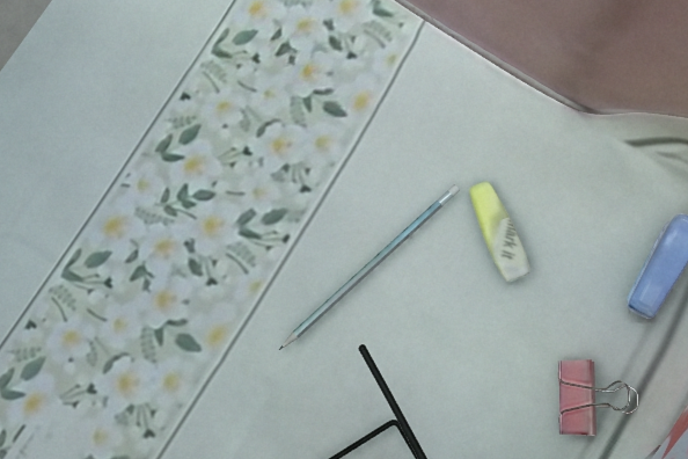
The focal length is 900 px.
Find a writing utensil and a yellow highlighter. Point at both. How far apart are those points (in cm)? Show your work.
Writing utensil: pixel (372, 266), depth: about 71.7 cm
Yellow highlighter: pixel (507, 235), depth: about 71.2 cm
Difference across the image: about 11.0 cm
Depth difference = 71.7 - 71.2 = 0.5 cm
Straight-line distance = sqrt(difference across the image^2 + depth difference^2) = sqrt(11.0^2 + 0.5^2) = 11.0 cm
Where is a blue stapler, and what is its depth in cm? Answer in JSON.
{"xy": [671, 256], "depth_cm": 66.3}
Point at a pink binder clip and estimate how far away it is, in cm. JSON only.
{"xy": [573, 376], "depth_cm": 68.0}
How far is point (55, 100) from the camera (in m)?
0.780
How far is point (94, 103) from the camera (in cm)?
77.6
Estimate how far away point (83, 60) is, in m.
0.788
